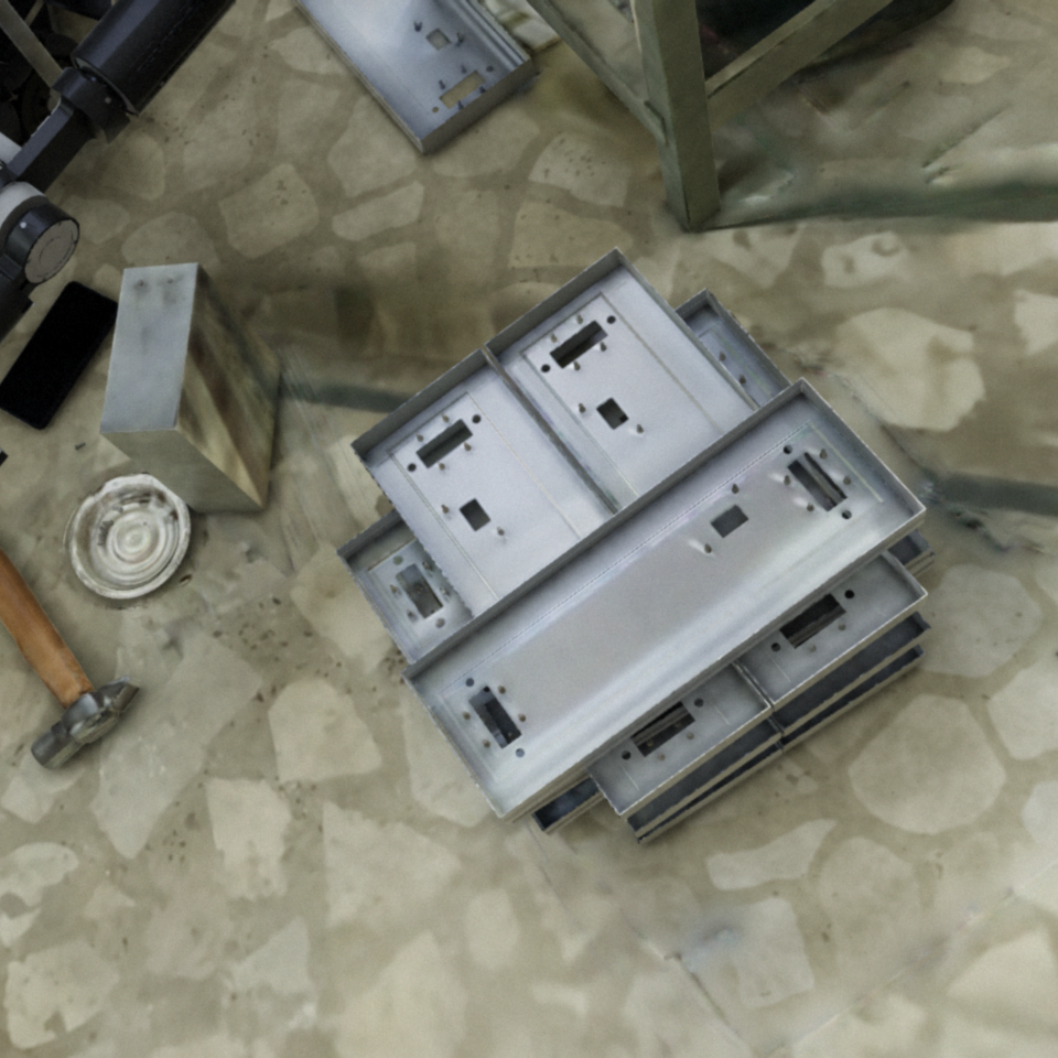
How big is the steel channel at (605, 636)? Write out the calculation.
Physical span ≈ 38.6 cm
Endpoints: (452, 748), (867, 446)
Apparent span = √((867 − 452)² + (748 − 446)²) = 513 px
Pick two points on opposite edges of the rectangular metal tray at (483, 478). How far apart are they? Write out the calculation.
Physical span ≈ 13.9 cm
Endpoints: (411, 531), (547, 431)
Apparent span = √((547 − 411)² + (531 − 431)²) = 169 px
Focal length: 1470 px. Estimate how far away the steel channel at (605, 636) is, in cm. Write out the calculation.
Depth = focal length × physical span ÷ apparent span = 1470 × 38.6 ÷ 513 = 110.6 cm
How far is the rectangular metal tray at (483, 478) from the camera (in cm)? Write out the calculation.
Depth = focal length × physical span ÷ apparent span = 1470 × 13.9 ÷ 169 = 120.9 cm
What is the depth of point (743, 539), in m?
1.103
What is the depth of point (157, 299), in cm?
124.7
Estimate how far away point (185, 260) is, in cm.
150.9
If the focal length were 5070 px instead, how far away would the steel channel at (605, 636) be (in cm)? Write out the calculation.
Depth = focal length × physical span ÷ apparent span = 5070 × 38.6 ÷ 513 = 381.5 cm
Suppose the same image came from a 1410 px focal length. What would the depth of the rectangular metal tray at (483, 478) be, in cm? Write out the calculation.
Depth = focal length × physical span ÷ apparent span = 1410 × 13.9 ÷ 169 = 116.0 cm
